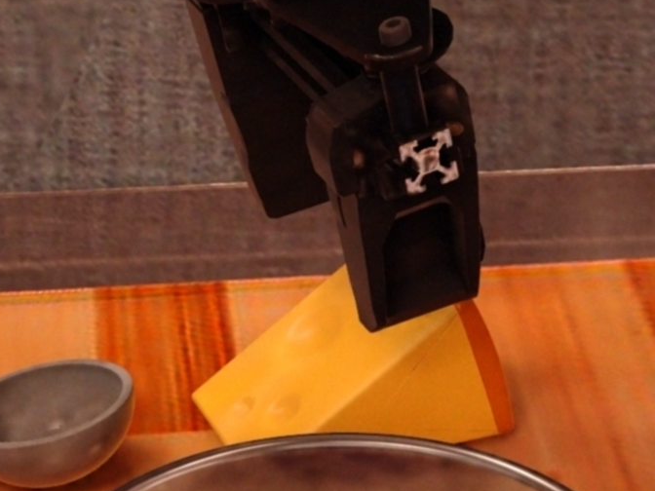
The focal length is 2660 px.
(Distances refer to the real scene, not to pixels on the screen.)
Operator: For the log: distance between the spot at pixel column 298, row 404 and the spot at pixel column 175, row 21? A rough figure will do.
Robot: approx 15 centimeters
Operator: distance from camera to the scoop spoon seen at column 41, row 421? A rough figure will do.
Robot: Approximately 54 centimeters.
Operator: What's the range from the camera to the spot at pixel column 284, row 185? A rough figure will do.
Robot: Depth: 55 centimeters.
Operator: Tell me whether the spot at pixel column 175, row 21 is closer to the camera than the spot at pixel column 298, row 404. (Y/N)
Robot: N
Operator: Depth ordering question: the spot at pixel column 272, row 207 in front of the spot at pixel column 399, row 38 relative to the camera? (Y/N)
Robot: N
